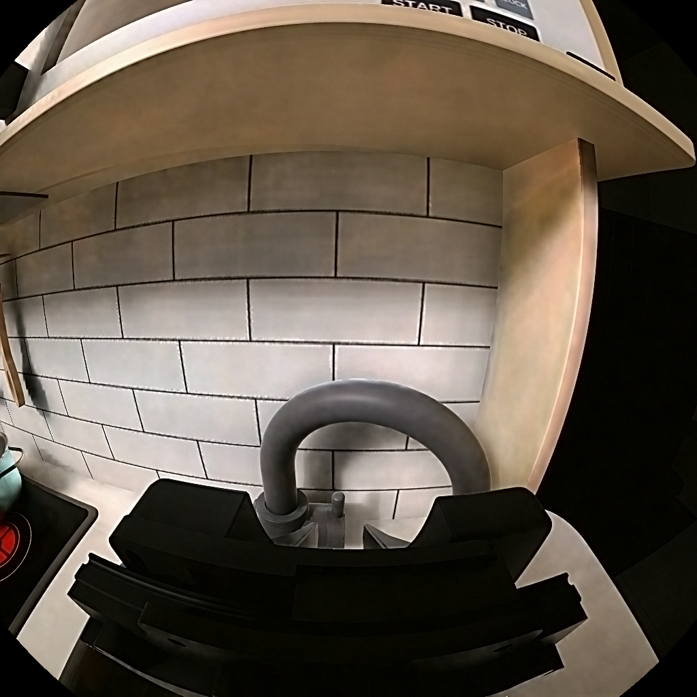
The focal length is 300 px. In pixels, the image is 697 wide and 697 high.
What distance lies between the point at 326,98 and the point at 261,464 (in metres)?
0.175

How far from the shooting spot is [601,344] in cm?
90.5

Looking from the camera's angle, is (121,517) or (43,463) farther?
(43,463)

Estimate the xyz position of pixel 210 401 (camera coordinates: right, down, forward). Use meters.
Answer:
(-0.090, 0.035, 0.183)

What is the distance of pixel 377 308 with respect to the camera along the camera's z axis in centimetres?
16.7

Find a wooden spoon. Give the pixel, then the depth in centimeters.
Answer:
(9, 371), 14.8 centimeters

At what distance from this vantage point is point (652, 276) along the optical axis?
736 mm

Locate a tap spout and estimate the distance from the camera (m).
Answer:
(436, 432), 0.118 m

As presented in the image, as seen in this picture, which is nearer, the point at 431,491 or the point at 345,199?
the point at 345,199

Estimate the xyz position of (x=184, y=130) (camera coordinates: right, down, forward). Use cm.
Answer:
(-7.1, -9.5, 9.5)

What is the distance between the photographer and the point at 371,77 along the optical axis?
6.8 centimetres

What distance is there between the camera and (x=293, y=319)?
168 mm

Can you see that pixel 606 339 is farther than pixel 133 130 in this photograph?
Yes

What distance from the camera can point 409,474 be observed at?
0.202 metres

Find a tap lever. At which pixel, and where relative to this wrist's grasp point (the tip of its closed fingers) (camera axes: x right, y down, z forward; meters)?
(338, 508), offset (-0.002, 0.004, 0.029)

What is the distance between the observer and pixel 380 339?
17.2 centimetres

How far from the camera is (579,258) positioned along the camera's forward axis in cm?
9.1

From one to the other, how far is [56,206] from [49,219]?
14mm

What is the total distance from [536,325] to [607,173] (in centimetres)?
9.5

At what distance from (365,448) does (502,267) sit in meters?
0.142
